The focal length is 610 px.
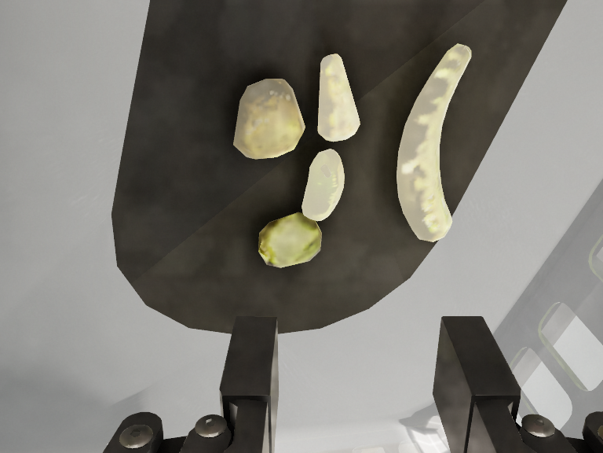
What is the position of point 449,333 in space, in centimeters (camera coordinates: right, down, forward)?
(2.5, 1.8, 10.4)

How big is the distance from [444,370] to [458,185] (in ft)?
0.49

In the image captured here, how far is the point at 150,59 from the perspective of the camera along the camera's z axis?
0.17 metres

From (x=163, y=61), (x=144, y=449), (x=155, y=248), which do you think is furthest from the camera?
(x=155, y=248)

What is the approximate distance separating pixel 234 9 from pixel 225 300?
0.12 m

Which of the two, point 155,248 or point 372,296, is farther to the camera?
point 372,296

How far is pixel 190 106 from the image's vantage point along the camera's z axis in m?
0.19

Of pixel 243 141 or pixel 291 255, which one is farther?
pixel 291 255

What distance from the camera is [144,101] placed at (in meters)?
0.18

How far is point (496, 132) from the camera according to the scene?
235 millimetres

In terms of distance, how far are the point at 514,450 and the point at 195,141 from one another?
14.3cm

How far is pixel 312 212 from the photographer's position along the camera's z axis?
21.2cm

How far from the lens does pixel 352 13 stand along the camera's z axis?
186 millimetres

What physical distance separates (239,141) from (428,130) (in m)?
0.06

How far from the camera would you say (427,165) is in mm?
213

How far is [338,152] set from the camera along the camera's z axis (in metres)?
0.22

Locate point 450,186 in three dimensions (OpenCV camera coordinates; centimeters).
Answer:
(6.0, -1.6, 24.6)
